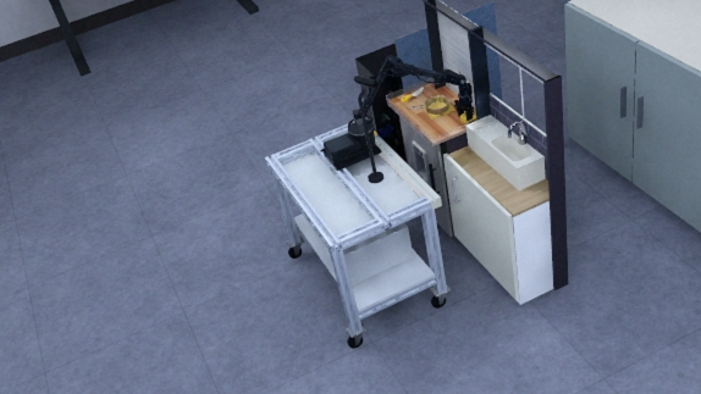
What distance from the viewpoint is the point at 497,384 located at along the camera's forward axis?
292.8 cm

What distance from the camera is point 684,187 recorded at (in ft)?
10.662

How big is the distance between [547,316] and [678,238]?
659 millimetres

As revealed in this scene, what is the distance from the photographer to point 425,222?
2997 millimetres

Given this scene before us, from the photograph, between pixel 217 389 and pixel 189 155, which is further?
pixel 189 155

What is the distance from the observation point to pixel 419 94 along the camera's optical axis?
351.4 cm

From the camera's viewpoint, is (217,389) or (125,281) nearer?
(217,389)

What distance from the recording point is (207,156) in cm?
443.3

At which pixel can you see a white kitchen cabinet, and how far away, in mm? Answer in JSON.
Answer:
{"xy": [495, 221], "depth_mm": 3059}

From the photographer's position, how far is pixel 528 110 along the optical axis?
13.862 feet

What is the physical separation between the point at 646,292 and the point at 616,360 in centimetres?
35.7

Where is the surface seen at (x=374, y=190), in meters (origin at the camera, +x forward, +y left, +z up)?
(3.120, -0.089, 0.023)

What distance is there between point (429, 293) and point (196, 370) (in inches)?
37.85

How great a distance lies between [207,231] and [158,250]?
24.0cm

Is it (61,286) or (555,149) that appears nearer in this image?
(555,149)

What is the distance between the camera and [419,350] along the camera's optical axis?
10.221ft

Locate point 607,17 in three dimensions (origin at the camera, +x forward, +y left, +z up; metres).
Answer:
(3.351, -1.025, 0.716)

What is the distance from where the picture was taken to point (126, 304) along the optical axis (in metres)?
3.621
